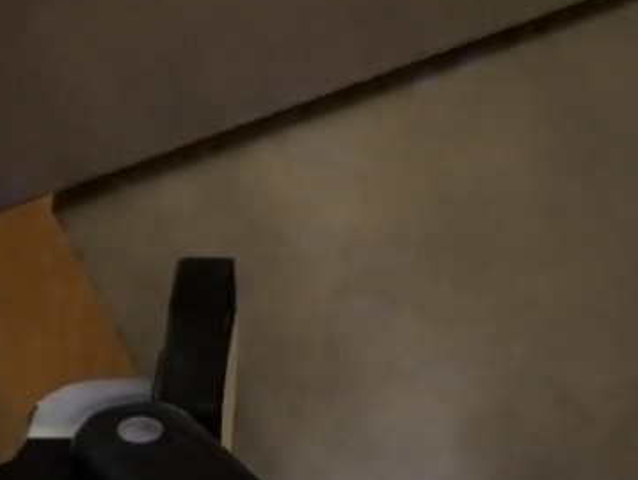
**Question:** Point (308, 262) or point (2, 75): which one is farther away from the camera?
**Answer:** point (308, 262)

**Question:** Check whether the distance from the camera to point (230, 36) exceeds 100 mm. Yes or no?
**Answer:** yes

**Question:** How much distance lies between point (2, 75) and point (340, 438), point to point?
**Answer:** ~86 mm

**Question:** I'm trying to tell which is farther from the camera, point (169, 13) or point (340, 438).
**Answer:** point (340, 438)

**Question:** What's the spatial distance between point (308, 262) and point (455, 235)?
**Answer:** ~23 mm

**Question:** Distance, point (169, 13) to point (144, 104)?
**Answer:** ~14 mm

